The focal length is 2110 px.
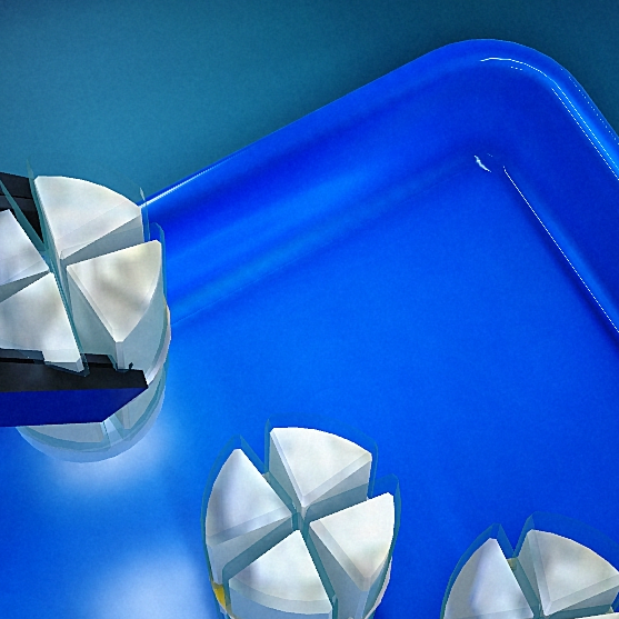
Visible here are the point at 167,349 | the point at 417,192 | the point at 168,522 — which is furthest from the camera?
the point at 417,192

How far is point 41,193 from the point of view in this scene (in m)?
0.422

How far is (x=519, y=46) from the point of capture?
0.543 meters

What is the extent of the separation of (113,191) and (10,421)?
5.1cm

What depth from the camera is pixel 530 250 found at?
553 millimetres

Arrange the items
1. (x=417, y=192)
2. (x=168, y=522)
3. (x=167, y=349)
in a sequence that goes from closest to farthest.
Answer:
1. (x=167, y=349)
2. (x=168, y=522)
3. (x=417, y=192)

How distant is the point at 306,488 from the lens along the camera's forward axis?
0.453 metres

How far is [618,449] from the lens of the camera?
53.2 centimetres

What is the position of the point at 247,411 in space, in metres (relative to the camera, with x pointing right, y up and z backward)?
(-0.016, -0.026, -0.534)

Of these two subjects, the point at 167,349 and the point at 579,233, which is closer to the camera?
the point at 167,349

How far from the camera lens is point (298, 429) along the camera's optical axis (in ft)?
1.506

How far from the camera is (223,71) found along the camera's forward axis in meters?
0.576

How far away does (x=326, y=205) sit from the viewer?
548 mm

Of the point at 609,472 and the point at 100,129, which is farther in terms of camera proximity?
the point at 100,129

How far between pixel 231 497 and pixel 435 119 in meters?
0.140

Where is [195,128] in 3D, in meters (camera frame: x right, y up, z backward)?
(-0.031, 0.049, -0.569)

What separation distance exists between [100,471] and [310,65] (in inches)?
5.10

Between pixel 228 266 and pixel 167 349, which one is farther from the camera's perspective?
pixel 228 266

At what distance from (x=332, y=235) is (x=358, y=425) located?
53mm

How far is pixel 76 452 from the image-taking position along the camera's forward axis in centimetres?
46.5

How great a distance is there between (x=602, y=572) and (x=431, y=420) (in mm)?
93

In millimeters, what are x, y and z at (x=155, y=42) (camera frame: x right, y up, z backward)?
(-42, 73, -579)
